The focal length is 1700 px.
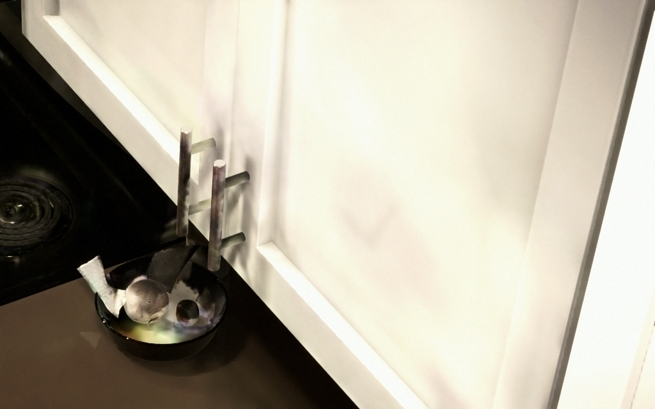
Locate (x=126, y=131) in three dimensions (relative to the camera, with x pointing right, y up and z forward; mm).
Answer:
(-215, 78, 1818)

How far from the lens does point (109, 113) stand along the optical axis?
1.84 m

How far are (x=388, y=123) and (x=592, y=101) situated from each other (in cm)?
28.0

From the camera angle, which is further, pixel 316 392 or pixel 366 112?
pixel 316 392

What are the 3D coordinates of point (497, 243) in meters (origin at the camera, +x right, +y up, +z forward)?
(0.131, -0.030, 1.314)

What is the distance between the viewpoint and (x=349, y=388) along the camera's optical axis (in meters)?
1.57

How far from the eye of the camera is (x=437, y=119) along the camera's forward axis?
4.363 ft

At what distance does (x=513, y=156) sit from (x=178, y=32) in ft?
1.71

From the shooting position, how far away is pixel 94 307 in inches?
90.16

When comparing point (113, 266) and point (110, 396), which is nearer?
point (110, 396)

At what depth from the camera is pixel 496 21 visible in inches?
48.12

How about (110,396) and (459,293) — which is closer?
(459,293)

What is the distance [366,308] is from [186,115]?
321 mm

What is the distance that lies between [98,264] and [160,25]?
62.9 cm

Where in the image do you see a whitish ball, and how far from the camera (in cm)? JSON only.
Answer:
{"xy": [143, 305], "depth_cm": 222.8}

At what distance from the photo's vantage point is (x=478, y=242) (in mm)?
1336

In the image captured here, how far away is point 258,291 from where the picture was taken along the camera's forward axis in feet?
5.46

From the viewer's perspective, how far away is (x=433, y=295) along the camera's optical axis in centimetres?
142.1
